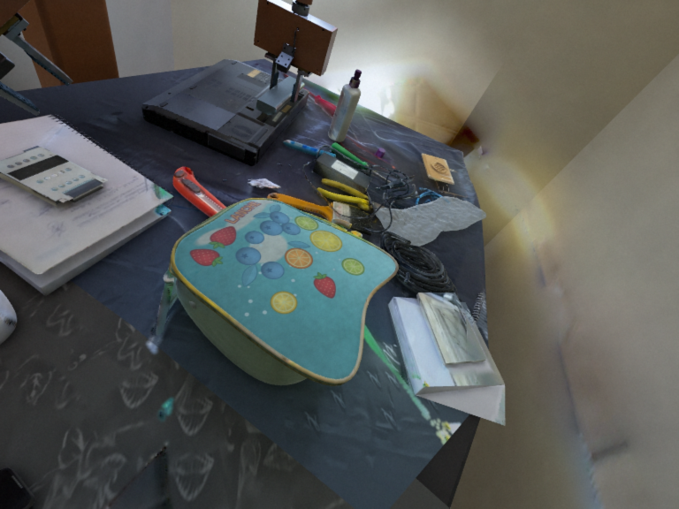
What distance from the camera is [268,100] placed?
0.70m

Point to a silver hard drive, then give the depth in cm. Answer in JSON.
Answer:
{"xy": [39, 173], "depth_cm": 44.4}

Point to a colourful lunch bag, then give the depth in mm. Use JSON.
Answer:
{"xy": [267, 310], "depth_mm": 313}

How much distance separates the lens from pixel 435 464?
0.41m

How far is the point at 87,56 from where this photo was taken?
772 millimetres

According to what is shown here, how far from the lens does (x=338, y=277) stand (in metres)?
0.36

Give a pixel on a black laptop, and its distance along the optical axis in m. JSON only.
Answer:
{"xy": [236, 140], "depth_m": 0.650}

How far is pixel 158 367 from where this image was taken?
0.38 m

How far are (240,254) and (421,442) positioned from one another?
1.112 ft

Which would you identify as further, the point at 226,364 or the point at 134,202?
the point at 134,202

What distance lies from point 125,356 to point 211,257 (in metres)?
0.17

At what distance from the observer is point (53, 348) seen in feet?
1.18

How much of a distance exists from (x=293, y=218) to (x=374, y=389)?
0.26m

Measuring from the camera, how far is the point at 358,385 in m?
0.45

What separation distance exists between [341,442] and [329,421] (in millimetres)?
28

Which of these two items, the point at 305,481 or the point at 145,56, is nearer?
the point at 305,481

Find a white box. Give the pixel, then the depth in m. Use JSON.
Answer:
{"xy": [481, 382], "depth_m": 0.488}

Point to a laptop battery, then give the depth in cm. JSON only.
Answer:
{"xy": [265, 103], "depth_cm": 68.5}

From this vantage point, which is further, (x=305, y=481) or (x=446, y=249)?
(x=446, y=249)

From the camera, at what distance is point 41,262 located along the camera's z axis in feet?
1.24

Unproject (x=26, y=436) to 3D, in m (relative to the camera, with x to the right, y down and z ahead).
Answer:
(-0.303, 0.176, 0.309)

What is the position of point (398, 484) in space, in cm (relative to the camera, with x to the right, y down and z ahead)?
(7.1, 27.7, 38.4)
